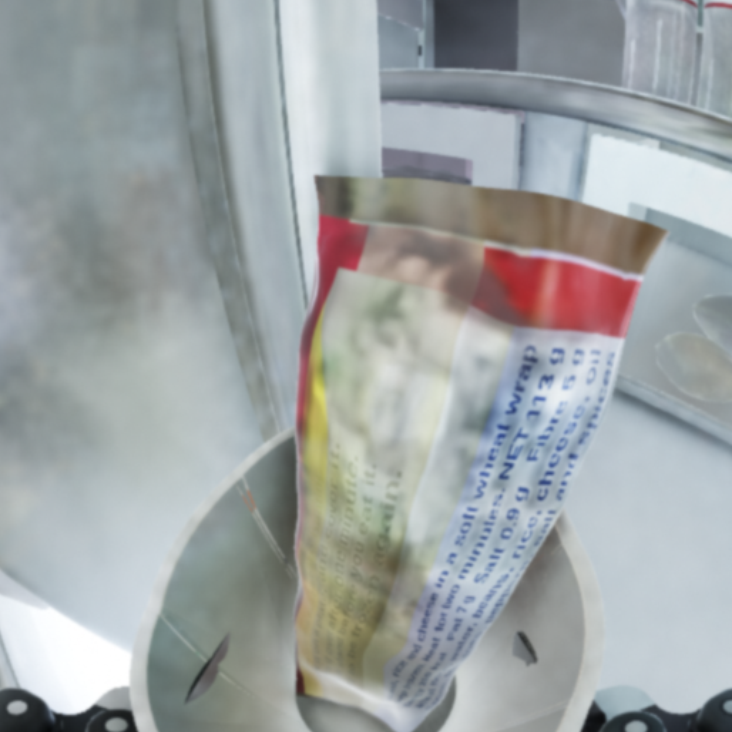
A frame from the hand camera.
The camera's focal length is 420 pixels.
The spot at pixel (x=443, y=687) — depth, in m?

It's 0.091 m away.

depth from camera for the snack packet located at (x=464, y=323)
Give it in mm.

About 67 mm from the camera.

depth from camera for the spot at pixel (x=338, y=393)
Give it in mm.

The depth is 76 mm.

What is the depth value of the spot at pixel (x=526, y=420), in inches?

Roughly 2.5 in.

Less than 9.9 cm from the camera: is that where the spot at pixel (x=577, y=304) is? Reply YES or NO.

YES

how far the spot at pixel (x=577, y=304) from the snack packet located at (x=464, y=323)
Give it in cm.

Straight line: 1.9 cm.

